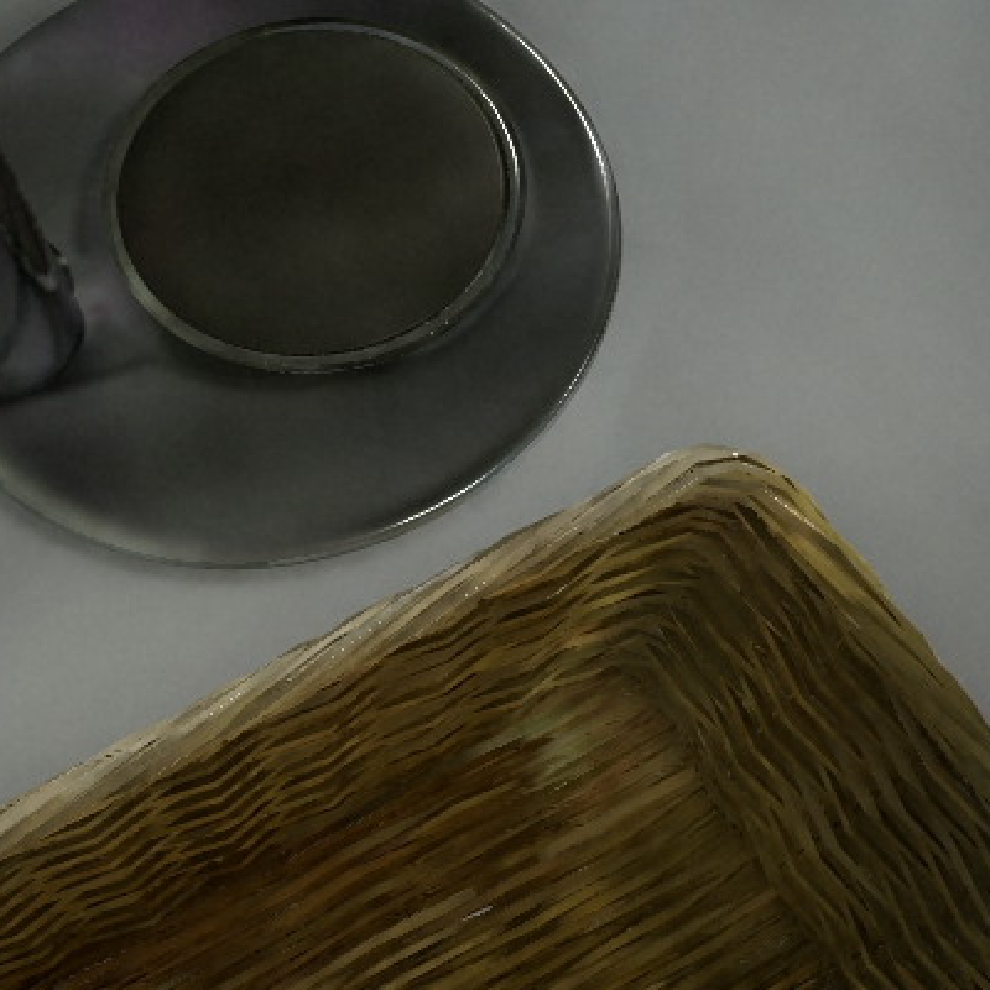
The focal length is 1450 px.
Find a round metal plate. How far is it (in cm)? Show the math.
Position in the image: (347, 253)
Edges: (116, 194), (504, 194)
Span in pixels = 504 − 116 = 388 px
Real span ≈ 11.7 cm
Distance = focal length × real span ÷ span in pixels = 1450 × 11.7 ÷ 388 = 43.7 cm
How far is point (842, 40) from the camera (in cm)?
45.6
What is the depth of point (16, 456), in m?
0.410
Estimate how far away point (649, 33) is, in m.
0.462
